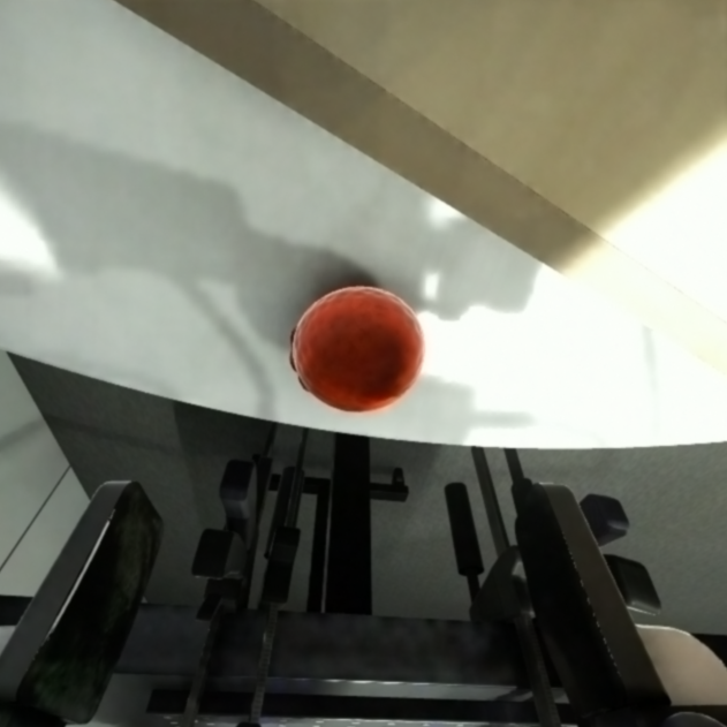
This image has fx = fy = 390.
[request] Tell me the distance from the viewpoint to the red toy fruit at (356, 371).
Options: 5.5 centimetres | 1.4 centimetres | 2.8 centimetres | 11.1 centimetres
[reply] 11.1 centimetres
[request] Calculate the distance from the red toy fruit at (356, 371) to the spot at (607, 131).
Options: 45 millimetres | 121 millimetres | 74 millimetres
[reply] 74 millimetres
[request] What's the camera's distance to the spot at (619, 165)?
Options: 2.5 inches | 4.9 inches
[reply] 2.5 inches
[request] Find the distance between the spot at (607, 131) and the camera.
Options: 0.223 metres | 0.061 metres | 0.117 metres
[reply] 0.061 metres
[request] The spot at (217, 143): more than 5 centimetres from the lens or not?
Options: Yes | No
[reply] Yes
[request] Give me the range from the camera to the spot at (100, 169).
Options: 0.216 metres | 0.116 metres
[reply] 0.116 metres
